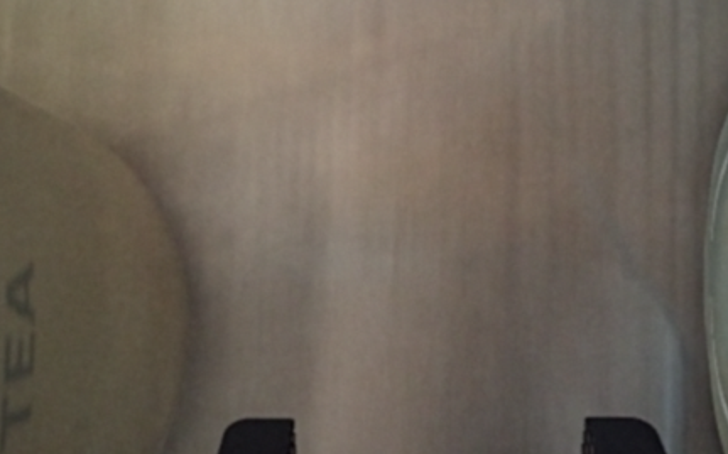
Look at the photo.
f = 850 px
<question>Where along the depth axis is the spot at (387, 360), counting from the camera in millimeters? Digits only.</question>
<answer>233</answer>
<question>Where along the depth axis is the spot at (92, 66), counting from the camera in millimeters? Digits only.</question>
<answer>245</answer>
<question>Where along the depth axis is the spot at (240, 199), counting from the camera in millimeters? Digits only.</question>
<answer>239</answer>
